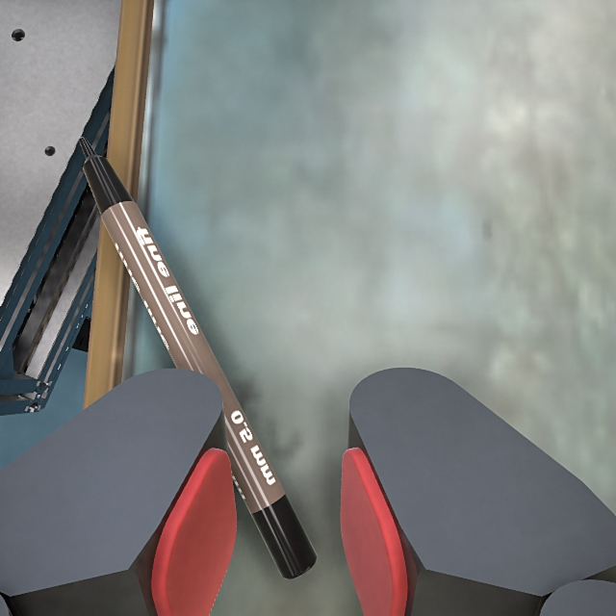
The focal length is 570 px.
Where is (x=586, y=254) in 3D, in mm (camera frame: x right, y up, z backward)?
(78, 15, -158)

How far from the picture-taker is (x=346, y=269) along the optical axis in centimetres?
15.7

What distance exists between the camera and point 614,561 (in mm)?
85

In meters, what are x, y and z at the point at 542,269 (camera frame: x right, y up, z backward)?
(0.065, 0.011, -0.158)

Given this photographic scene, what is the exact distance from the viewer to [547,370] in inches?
6.06

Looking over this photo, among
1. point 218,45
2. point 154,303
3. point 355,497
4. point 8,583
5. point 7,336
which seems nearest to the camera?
point 8,583

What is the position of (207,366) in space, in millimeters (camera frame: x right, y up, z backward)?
(-25, -15, -143)

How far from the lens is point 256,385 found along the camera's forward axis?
0.153 meters

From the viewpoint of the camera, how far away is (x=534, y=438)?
152mm

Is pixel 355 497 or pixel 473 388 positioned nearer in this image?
pixel 355 497

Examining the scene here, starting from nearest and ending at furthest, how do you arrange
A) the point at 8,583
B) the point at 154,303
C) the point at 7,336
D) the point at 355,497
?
the point at 8,583 < the point at 355,497 < the point at 154,303 < the point at 7,336

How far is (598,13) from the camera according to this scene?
0.168 meters

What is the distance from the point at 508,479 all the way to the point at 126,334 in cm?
10.4

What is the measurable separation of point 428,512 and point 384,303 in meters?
0.072

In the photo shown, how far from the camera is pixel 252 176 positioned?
0.161 meters

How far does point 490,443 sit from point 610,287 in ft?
0.255

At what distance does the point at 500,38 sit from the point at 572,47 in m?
0.021

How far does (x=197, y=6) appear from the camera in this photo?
167mm

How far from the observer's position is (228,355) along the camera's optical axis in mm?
154

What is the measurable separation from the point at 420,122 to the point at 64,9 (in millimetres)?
518

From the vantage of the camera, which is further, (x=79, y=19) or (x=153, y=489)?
(x=79, y=19)

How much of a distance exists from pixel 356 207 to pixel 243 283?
0.038 meters

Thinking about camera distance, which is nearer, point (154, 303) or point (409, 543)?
point (409, 543)
